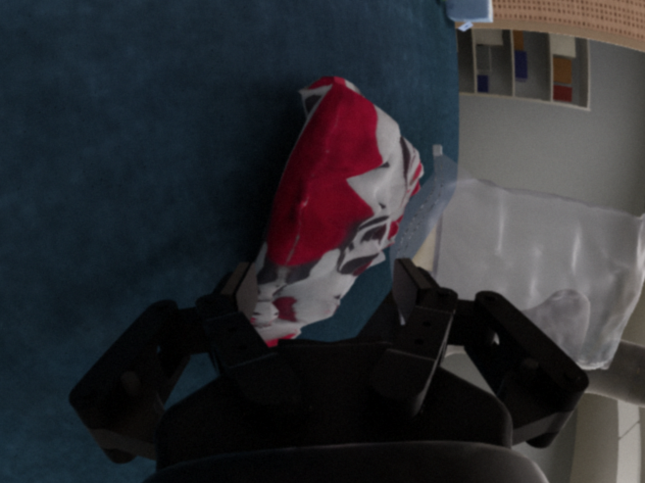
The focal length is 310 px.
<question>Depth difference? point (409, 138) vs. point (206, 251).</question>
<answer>around 26.5cm</answer>
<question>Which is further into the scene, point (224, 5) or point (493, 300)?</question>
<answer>point (224, 5)</answer>
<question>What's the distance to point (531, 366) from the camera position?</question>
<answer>around 6.3cm</answer>
